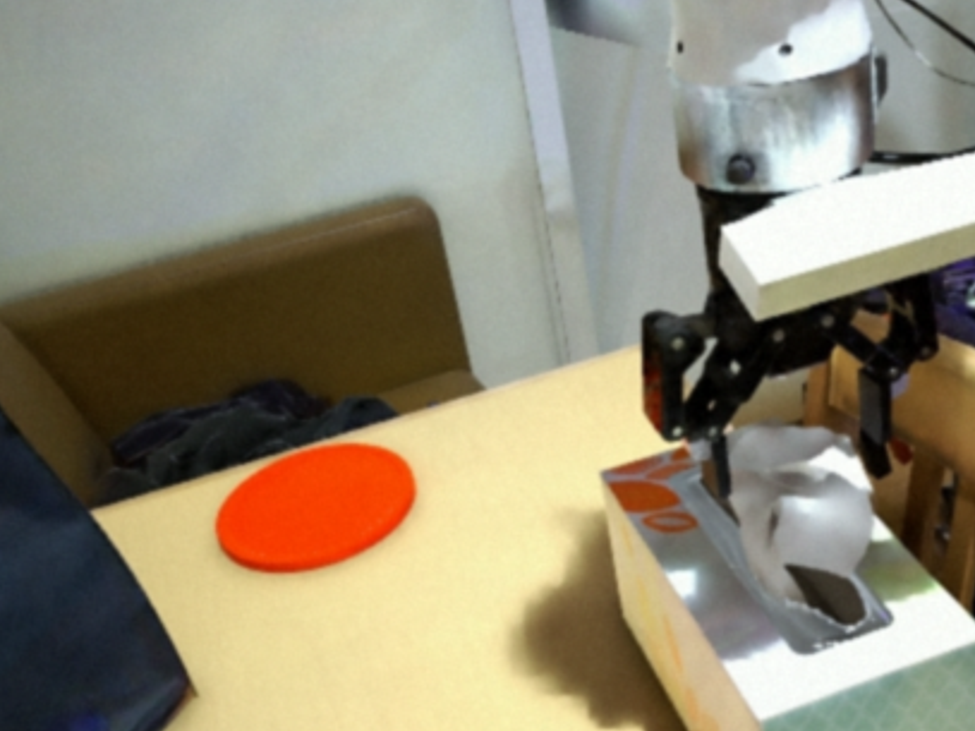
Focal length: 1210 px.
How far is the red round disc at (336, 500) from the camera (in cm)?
92.2
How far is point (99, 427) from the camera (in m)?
1.71
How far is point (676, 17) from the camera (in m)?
0.51
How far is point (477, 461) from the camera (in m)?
0.99
